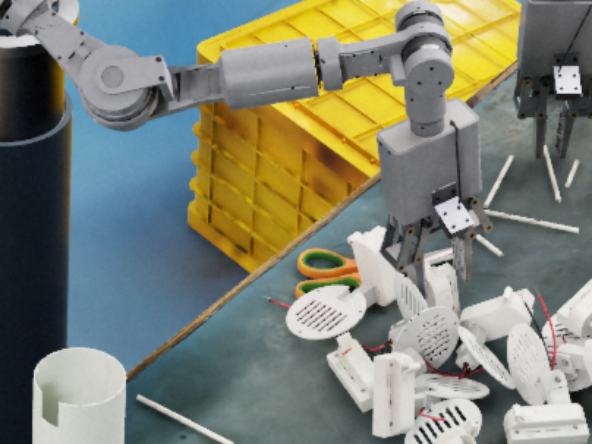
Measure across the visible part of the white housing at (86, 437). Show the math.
True size ≈ 8.4 cm
Edges: (32, 436), (124, 438)
Apparent size = √((124 − 32)² + (438 − 436)²) = 92 px
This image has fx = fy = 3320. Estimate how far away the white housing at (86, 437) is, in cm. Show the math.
Depth = focal length × true size ÷ apparent size = 3320 × 8.4 ÷ 92 = 303.1 cm
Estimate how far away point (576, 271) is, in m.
3.508
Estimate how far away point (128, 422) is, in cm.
325.4
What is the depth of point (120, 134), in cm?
507.7
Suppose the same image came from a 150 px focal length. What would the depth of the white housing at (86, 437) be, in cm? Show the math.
Depth = focal length × true size ÷ apparent size = 150 × 8.4 ÷ 92 = 13.7 cm
